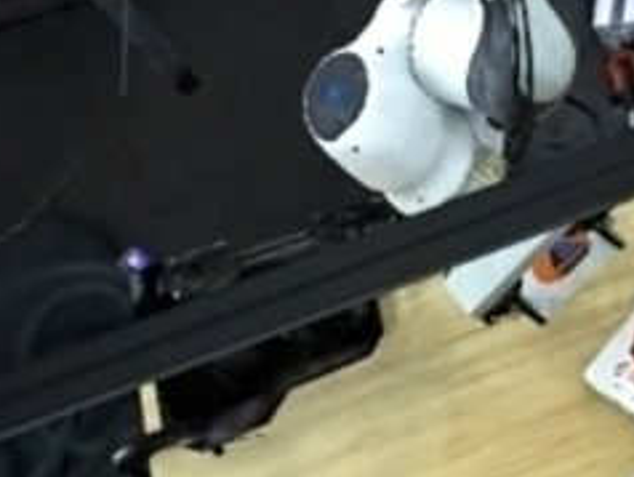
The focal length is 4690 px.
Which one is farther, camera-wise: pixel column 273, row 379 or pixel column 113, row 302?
pixel column 113, row 302
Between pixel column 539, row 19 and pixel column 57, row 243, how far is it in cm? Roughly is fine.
approx. 179 cm
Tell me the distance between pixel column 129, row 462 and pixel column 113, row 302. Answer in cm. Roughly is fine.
approx. 113 cm
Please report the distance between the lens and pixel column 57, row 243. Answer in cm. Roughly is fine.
approx. 536 cm
